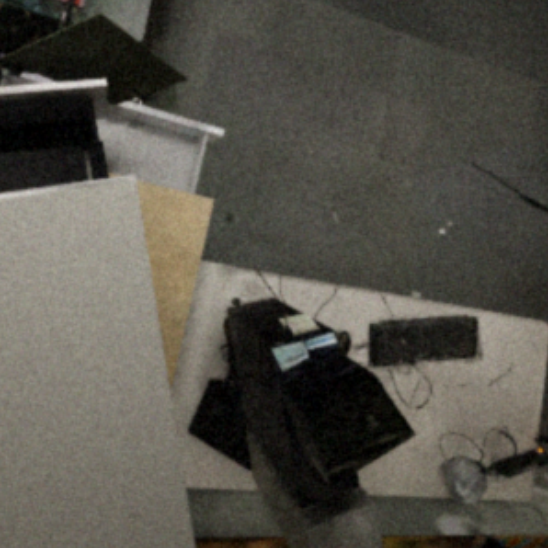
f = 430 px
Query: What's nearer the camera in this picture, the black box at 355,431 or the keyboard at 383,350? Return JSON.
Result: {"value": "black box"}
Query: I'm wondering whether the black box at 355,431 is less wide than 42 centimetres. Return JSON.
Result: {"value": true}
